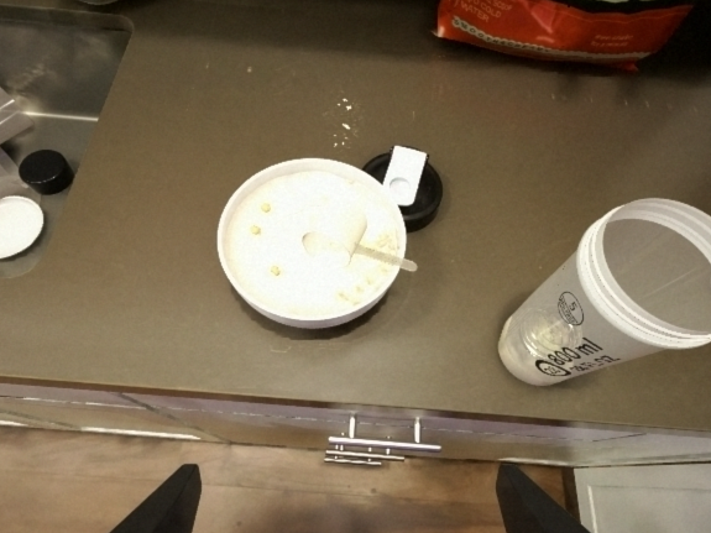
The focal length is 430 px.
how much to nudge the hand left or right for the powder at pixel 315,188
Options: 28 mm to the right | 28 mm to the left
28 mm to the left
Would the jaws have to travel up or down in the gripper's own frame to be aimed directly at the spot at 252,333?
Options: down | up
down
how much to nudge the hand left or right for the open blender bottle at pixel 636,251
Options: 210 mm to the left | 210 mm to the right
210 mm to the right
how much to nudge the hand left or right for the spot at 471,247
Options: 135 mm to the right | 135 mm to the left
135 mm to the right
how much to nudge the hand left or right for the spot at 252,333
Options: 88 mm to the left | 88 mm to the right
88 mm to the left
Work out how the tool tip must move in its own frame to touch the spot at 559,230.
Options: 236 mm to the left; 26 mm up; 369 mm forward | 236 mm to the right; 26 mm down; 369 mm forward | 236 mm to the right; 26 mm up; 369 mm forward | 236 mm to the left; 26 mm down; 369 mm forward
236 mm to the right; 26 mm down; 369 mm forward
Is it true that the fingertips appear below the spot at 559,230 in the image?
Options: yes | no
yes
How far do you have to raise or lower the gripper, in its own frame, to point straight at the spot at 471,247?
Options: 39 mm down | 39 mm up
39 mm down
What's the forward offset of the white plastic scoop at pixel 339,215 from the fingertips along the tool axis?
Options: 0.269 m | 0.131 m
0.269 m
